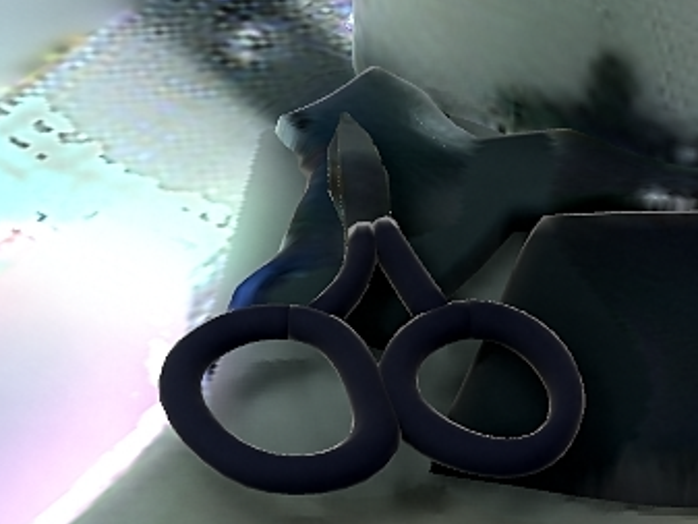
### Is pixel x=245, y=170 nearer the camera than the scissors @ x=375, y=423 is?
No.

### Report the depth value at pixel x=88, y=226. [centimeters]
Roughly 65.3 centimetres.

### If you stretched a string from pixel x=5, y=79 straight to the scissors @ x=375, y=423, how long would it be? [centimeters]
Roughly 15.3 centimetres.

